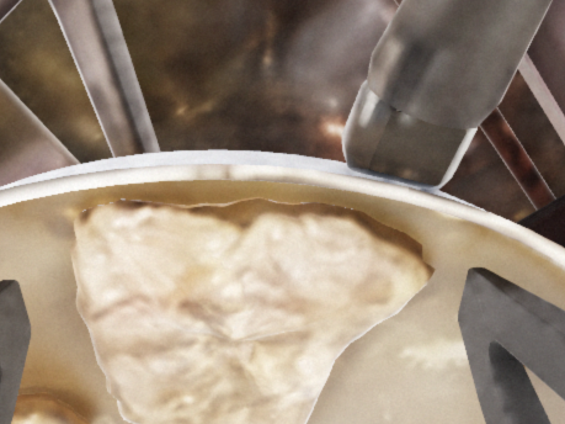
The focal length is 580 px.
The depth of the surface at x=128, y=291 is 11.6cm.
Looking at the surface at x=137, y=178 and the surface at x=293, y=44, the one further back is the surface at x=293, y=44.
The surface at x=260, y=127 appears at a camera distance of 23.2cm.
